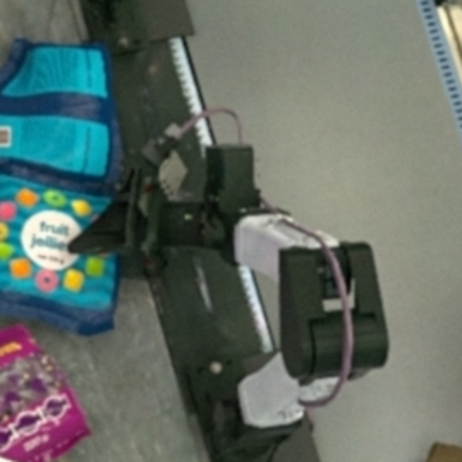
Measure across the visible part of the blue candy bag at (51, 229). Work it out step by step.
Real span ≈ 17.7 cm
Edges: (37, 319), (60, 178)
Apparent span = sqrt((60 - 37)^2 + (319 - 178)^2) = 143 px
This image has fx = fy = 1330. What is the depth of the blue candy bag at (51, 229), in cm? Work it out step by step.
Distance = focal length * real span / apparent span = 1330 * 17.7 / 143 = 164.6 cm
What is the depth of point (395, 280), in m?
1.76
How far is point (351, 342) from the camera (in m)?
1.24
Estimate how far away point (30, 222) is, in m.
1.56
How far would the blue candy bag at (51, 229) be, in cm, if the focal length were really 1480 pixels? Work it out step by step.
Distance = focal length * real span / apparent span = 1480 * 17.7 / 143 = 183.2 cm
